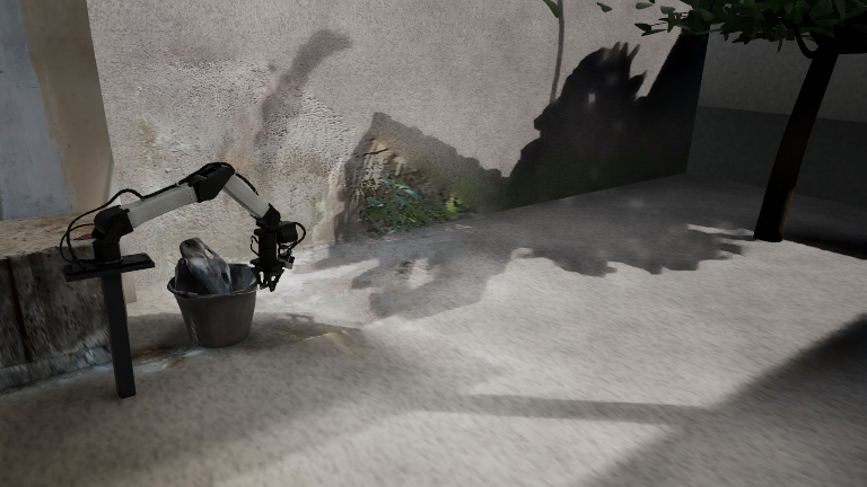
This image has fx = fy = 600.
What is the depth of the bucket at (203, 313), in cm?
188.8
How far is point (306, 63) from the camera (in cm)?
270.1
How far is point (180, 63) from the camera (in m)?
2.353
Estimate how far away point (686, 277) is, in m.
2.793
